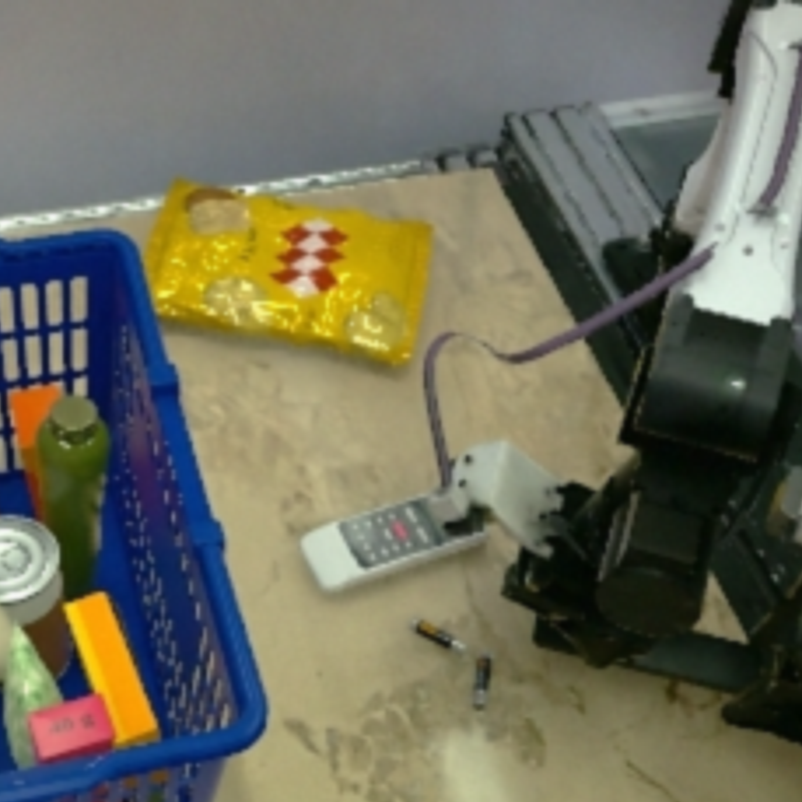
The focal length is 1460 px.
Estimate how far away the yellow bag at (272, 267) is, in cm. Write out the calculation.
True size ≈ 23.4 cm
Edge pixels: (147, 244), (423, 295)
Apparent size = √((423 − 147)² + (295 − 244)²) = 281 px
Distance from the camera = focal length × true size / apparent size = 1460 × 23.4 / 281 = 121.6 cm
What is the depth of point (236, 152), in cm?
134.9
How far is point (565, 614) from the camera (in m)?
0.904
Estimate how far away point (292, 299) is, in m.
1.179
